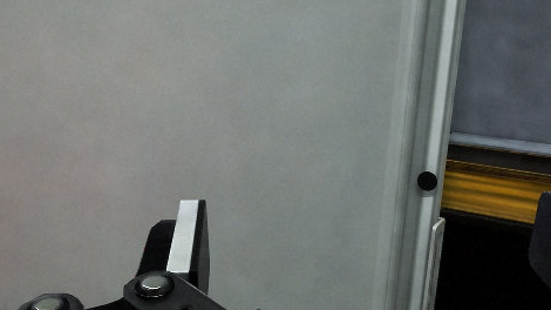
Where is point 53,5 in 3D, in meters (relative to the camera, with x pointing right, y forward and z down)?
(-0.181, 0.470, -0.122)

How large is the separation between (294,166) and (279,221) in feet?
0.133

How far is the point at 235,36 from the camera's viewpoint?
0.392 meters

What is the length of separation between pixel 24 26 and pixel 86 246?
19.5 cm

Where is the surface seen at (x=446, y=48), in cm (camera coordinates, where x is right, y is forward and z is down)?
(9.7, 34.9, -6.1)

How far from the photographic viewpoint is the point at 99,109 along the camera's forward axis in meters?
0.464

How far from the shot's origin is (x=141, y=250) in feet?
1.528

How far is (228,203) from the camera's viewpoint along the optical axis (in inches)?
16.41

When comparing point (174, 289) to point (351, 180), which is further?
point (351, 180)

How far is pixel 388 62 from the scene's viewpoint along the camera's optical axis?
1.135 ft

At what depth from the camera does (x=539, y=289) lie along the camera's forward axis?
0.739m

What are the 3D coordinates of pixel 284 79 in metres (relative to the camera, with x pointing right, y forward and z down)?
(0.005, 0.380, -0.048)

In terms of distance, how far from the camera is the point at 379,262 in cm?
36.8

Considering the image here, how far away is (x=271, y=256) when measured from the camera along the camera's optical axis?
40.6 centimetres

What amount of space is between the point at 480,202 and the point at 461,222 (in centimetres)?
63.5

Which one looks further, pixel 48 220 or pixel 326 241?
pixel 48 220

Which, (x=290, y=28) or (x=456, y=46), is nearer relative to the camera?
(x=456, y=46)

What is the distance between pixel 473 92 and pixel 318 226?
0.416 feet

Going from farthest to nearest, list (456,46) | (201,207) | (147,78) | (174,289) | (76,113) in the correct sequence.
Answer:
(76,113), (147,78), (456,46), (201,207), (174,289)

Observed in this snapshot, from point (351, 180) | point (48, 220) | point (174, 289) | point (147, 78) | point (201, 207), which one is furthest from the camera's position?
point (48, 220)

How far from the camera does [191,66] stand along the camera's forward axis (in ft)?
1.356

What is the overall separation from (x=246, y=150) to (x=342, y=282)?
107 mm

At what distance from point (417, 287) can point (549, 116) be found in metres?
0.128
